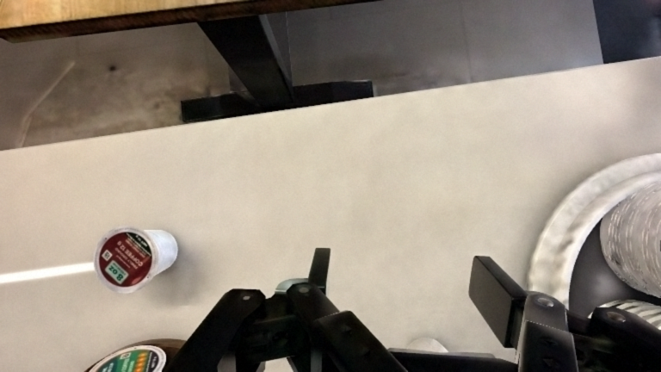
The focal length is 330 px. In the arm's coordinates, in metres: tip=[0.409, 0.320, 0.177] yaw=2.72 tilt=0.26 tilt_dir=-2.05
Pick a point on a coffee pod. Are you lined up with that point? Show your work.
Coffee pod: at (126, 260)
Going straight down, the gripper lands at: (370, 235)
Offset right in the picture: about -0.187 m
Offset up in the picture: about -0.023 m
Picture right, in the arm's axes = (cos(yaw), sin(yaw)) = (cos(2.72), sin(2.72)) = (-0.912, 0.409)
Picture up, in the arm's axes = (-sin(yaw), cos(yaw)) = (-0.409, -0.912)
Move = offset right * picture right + offset up * picture up = -0.187 * (-0.912, 0.409) + (-0.023) * (-0.409, -0.912) = (0.180, -0.056) m
New position = tip + move = (0.409, 0.320) + (0.180, -0.056) = (0.589, 0.264) m
Length of the move = sqrt(0.180^2 + (-0.056)^2) = 0.189 m
Lined up (within 0.02 m)? 0.189 >= 0.02, so no
